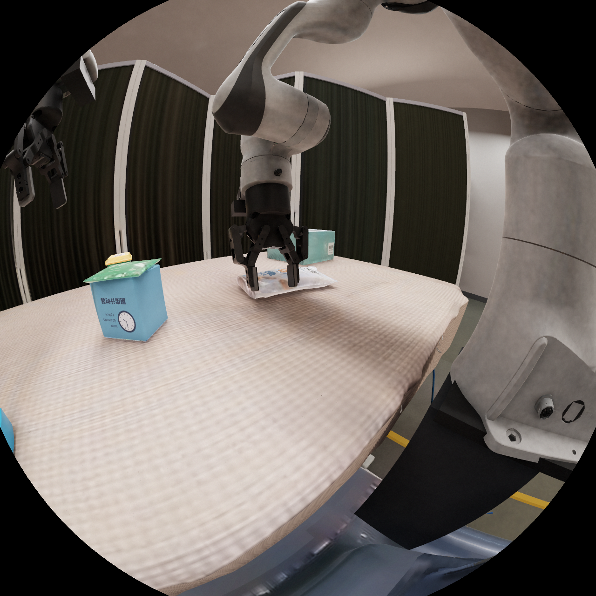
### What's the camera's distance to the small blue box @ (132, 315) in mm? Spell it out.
two hundred fifteen millimetres

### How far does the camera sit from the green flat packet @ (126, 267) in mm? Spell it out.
two hundred seventeen millimetres

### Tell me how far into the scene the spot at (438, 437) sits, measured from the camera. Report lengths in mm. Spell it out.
one hundred fifty millimetres

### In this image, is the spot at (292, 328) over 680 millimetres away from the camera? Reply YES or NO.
NO

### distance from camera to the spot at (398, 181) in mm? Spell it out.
one thousand one hundred twenty-eight millimetres

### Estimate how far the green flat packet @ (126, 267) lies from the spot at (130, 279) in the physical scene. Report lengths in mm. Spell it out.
thirty-four millimetres

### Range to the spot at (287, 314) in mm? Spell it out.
three hundred twenty-nine millimetres

